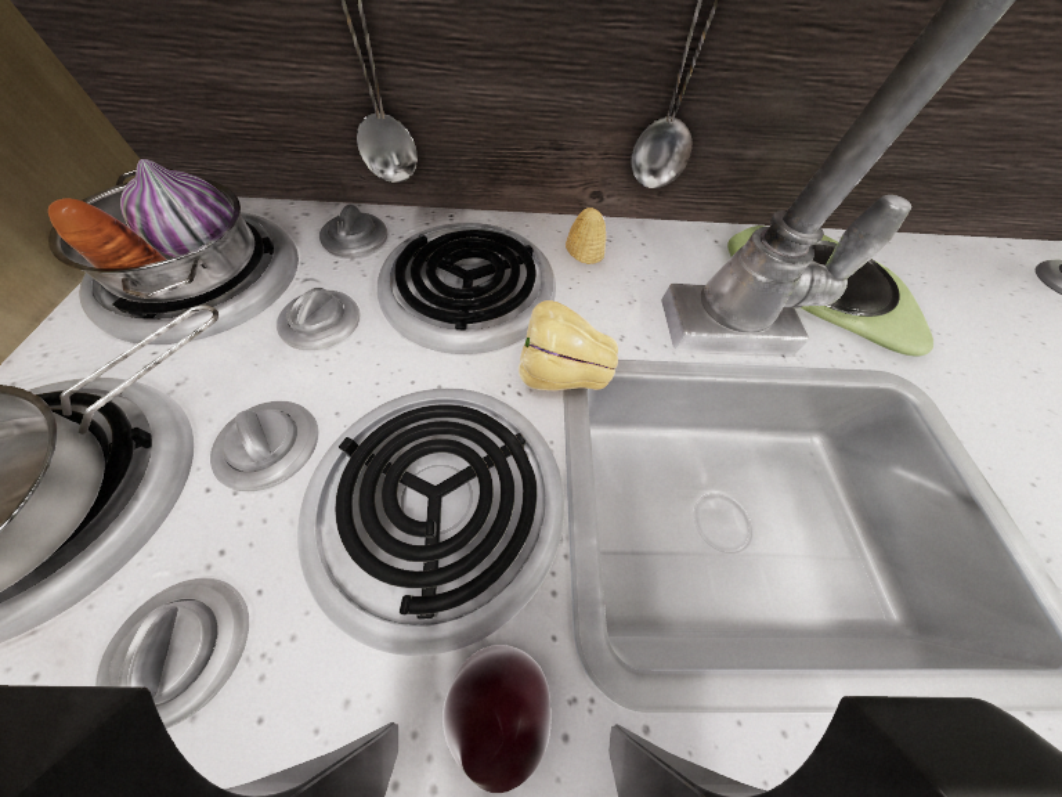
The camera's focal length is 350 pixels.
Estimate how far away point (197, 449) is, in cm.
19.6
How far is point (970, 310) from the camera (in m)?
0.292
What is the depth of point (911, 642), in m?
0.211
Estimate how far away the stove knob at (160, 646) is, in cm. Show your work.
Physical size ≈ 3.5 cm
Opposite edges: (128, 631), (204, 668)
Size in pixels = √((204 − 128)² + (668 − 631)²) = 85 px
Depth = focal length × physical size ÷ size in pixels = 350 × 3.5 ÷ 85 = 14.4 cm
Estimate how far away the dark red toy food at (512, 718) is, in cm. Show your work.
Physical size ≈ 3.9 cm
Opposite edges: (442, 718), (551, 718)
Size in pixels = 551 − 442 = 109 px
Depth = focal length × physical size ÷ size in pixels = 350 × 3.9 ÷ 109 = 12.5 cm
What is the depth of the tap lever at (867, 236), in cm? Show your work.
Physical size ≈ 2.3 cm
Opposite edges: (853, 221), (881, 250)
Size in pixels = √((881 − 853)² + (250 − 221)²) = 40 px
Depth = focal length × physical size ÷ size in pixels = 350 × 2.3 ÷ 40 = 20.1 cm
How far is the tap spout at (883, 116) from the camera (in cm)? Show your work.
Physical size ≈ 1.9 cm
Opposite edges: (868, 103), (902, 131)
Size in pixels = √((902 − 868)² + (131 − 103)²) = 44 px
Depth = focal length × physical size ÷ size in pixels = 350 × 1.9 ÷ 44 = 15.1 cm
